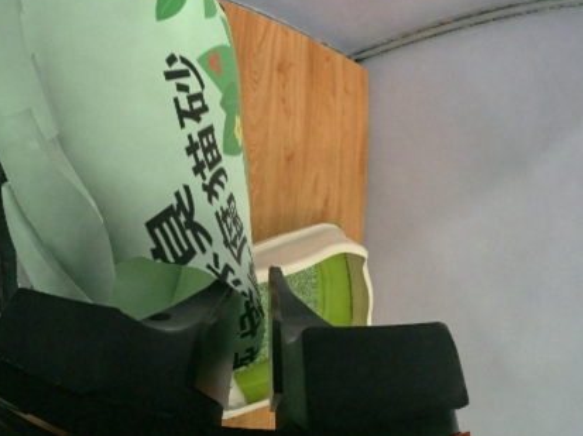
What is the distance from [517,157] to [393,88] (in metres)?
0.346

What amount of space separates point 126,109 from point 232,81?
83 mm

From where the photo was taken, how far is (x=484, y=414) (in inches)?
16.12

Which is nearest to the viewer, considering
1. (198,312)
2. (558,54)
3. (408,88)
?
(198,312)

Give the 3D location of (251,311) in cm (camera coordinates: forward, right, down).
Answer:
(14.7, -2.0, 4.9)

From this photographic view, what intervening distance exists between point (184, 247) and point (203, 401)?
4.8 centimetres

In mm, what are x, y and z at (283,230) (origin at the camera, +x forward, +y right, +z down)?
(556, -16, 24)

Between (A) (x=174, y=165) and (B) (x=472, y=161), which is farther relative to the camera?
(B) (x=472, y=161)

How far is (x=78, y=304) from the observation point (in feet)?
0.097

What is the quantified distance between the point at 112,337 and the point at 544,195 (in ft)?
1.911

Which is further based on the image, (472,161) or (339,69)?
(339,69)

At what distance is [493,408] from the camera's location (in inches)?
15.70

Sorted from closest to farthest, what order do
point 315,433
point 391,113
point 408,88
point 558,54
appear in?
point 315,433 → point 558,54 → point 408,88 → point 391,113

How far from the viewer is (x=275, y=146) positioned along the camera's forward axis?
0.533 m

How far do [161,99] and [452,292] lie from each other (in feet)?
1.966

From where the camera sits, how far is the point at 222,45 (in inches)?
4.74

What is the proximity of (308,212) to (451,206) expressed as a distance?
29.4 centimetres

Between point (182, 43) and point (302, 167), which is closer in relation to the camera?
point (182, 43)

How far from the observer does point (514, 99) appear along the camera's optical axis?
410 millimetres

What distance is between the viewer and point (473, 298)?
0.479 metres

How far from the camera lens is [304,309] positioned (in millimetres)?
86

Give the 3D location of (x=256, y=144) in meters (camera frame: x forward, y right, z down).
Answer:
(0.507, -0.062, -0.131)

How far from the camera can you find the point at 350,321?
57.6 centimetres
